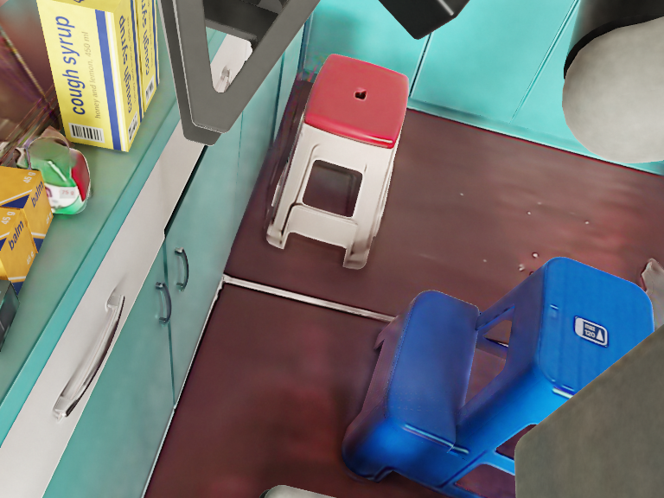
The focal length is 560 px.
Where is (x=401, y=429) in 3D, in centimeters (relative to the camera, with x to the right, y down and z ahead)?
(14.8, 38.3, 118.6)

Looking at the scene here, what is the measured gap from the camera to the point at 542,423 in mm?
427

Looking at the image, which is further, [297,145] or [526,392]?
[297,145]

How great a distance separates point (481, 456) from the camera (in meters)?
1.159

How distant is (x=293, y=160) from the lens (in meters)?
1.553

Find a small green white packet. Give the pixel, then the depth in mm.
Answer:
(55,156), 519 mm

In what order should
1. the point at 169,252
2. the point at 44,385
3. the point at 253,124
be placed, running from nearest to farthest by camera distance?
1. the point at 44,385
2. the point at 169,252
3. the point at 253,124

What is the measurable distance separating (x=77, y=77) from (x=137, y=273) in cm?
27.2

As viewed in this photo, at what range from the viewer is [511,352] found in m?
1.116

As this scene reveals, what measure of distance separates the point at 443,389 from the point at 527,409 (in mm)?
253

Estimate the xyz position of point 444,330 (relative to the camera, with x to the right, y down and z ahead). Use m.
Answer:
(0.274, 0.198, 1.355)

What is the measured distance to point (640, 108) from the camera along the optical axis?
294mm

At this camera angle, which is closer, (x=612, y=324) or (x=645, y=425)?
(x=645, y=425)

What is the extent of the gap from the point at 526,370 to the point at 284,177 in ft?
2.881

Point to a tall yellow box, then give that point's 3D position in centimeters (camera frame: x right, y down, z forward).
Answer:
[98, 82], at (-24.0, -17.2, 57.5)

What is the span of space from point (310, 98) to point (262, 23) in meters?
1.246

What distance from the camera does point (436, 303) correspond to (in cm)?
140.3

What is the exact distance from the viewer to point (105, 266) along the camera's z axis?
62.0cm

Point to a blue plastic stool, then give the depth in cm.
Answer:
[405,426], 118.3 cm

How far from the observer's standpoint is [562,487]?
0.373 meters
